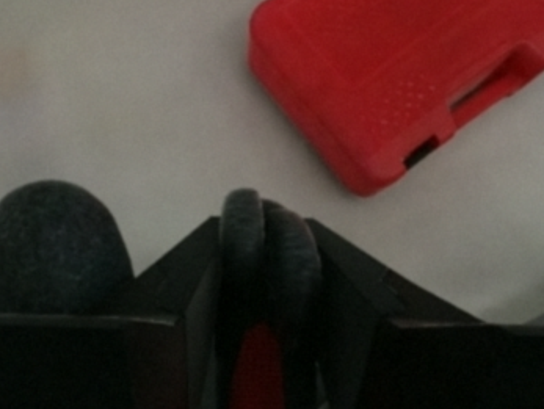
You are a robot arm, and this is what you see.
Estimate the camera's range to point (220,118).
38.9 cm.
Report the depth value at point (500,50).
35.9 cm.
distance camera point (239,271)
8.1 cm.
